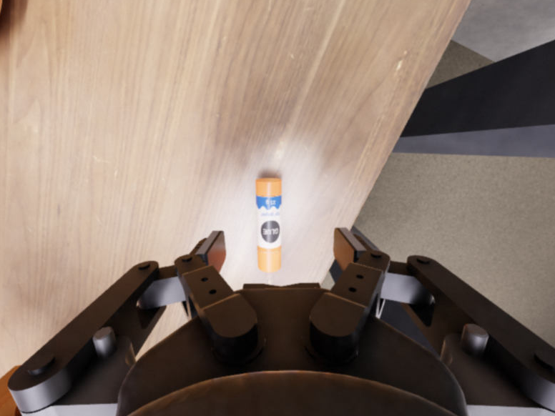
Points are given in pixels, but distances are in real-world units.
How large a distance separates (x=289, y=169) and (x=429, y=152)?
687mm

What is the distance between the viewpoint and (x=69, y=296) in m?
0.272

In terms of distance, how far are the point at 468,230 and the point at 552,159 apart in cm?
49.8

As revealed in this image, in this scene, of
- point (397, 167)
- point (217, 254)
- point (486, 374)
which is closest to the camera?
point (486, 374)

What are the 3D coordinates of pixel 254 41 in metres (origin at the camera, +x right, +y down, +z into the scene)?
(-0.025, -0.161, 0.206)

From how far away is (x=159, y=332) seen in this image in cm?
29.2

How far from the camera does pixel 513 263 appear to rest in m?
1.304

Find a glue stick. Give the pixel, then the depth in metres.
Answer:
[264,204], 0.222 metres

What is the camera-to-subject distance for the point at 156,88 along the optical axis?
0.696 ft

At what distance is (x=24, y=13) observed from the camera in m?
0.190

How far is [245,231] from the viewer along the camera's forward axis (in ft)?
0.846

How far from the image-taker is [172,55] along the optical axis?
205mm

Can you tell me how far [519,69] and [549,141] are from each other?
13.6cm

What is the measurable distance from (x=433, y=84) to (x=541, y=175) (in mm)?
756

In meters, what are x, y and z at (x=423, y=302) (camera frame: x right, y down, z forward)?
(0.064, 0.042, 0.099)

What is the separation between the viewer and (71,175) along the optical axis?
23.0 centimetres

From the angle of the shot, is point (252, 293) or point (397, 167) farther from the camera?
point (397, 167)

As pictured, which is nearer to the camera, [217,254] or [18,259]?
[217,254]
